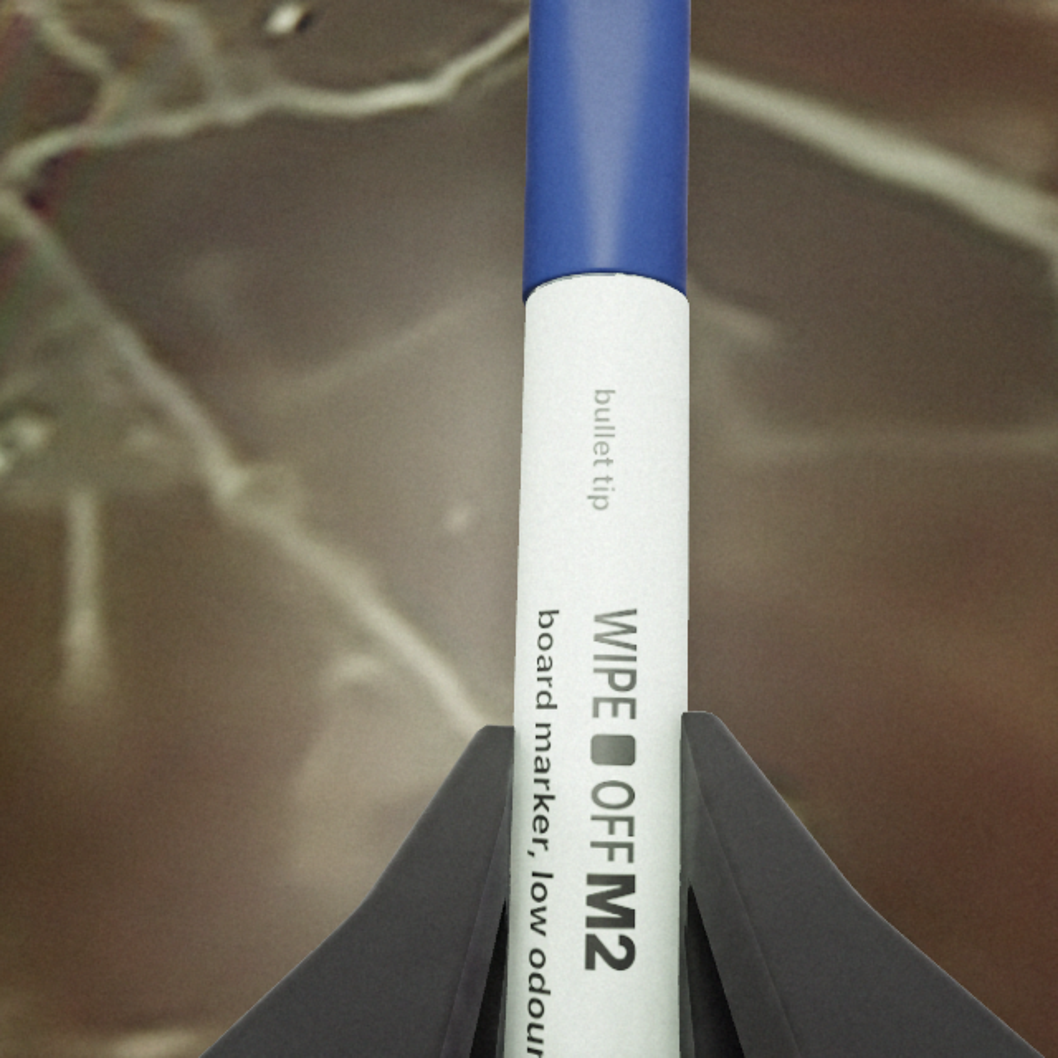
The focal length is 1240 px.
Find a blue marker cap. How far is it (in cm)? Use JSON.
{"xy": [579, 134], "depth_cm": 11.4}
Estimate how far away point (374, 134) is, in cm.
17.9
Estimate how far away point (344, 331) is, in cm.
16.9
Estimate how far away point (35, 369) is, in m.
0.168
